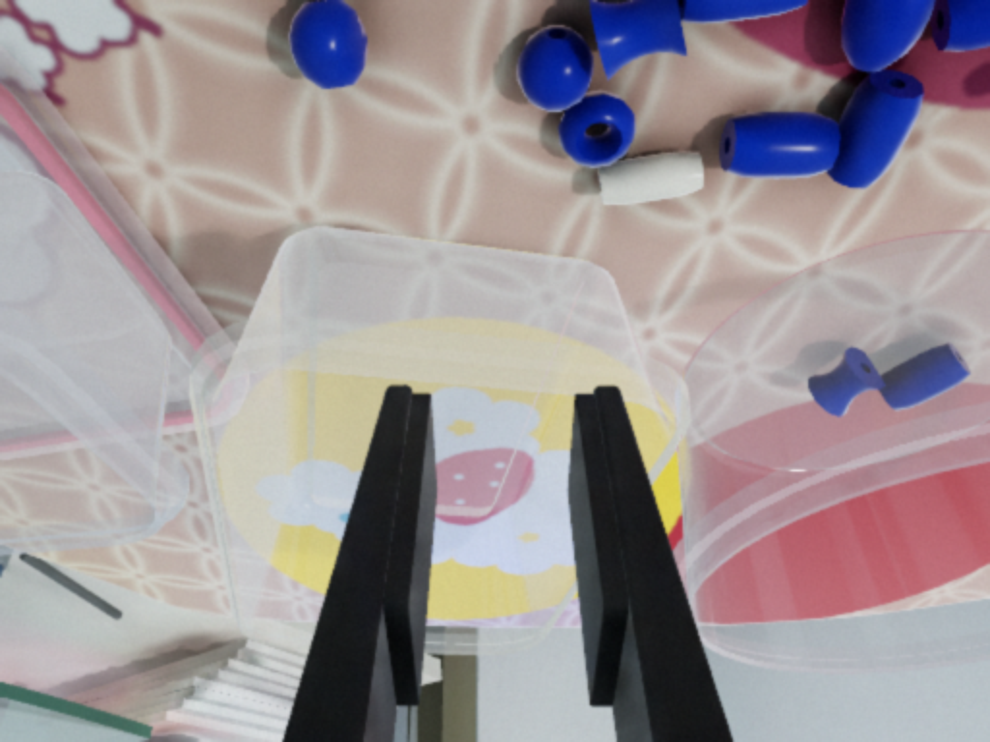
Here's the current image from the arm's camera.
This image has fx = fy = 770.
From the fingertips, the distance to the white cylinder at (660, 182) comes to 8 cm.
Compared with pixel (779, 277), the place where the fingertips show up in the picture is lower.
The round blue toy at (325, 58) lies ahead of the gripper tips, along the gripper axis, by 6 cm.
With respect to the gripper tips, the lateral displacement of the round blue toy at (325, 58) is 3 cm left.
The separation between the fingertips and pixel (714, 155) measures 10 cm.
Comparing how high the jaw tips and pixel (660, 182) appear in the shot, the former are lower.
